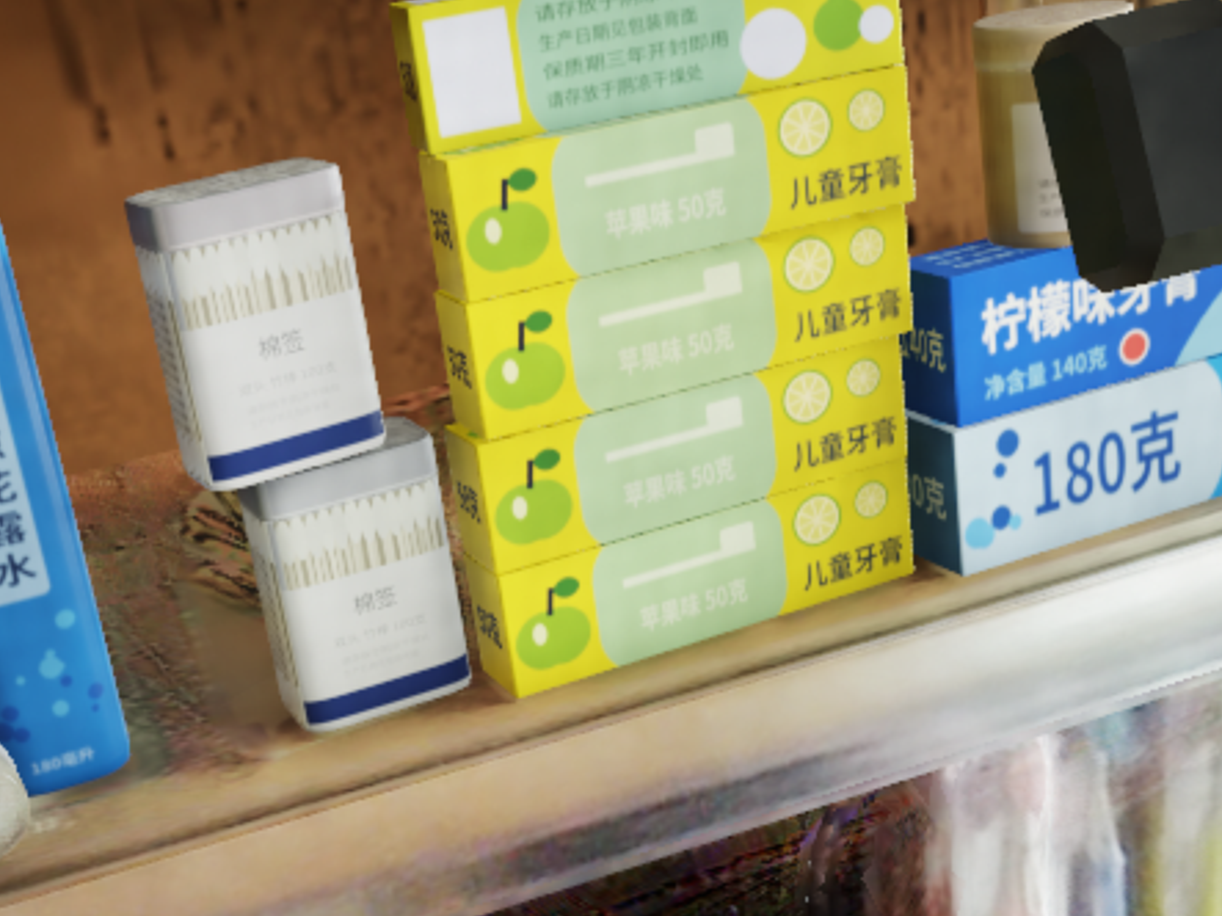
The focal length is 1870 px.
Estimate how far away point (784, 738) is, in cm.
56.2
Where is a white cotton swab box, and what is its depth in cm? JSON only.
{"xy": [384, 624], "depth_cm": 57.1}
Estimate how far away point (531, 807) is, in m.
0.54
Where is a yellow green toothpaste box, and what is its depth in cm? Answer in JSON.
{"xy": [588, 219], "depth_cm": 53.7}
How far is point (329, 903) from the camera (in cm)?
52.8
